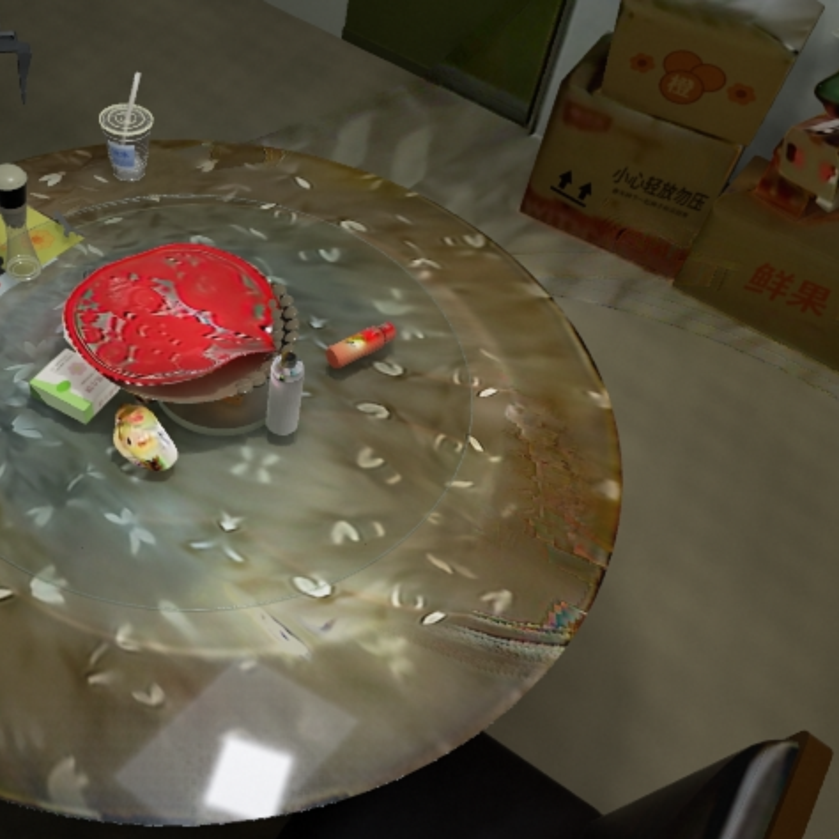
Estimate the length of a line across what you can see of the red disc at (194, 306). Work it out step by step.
Actual size: about 32.3 cm
Endpoints: (72, 345), (268, 284)
Apparent size = sqrt((268 - 72)^2 + (345 - 284)^2) = 205 px
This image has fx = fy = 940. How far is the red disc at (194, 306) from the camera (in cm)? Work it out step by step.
Depth = focal length * actual size / apparent size = 940 * 32.3 / 205 = 148.1 cm
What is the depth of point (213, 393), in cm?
134.6
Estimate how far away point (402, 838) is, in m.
1.391
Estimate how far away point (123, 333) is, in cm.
138.1
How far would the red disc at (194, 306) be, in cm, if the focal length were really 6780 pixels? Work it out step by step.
Depth = focal length * actual size / apparent size = 6780 * 32.3 / 205 = 1068.3 cm
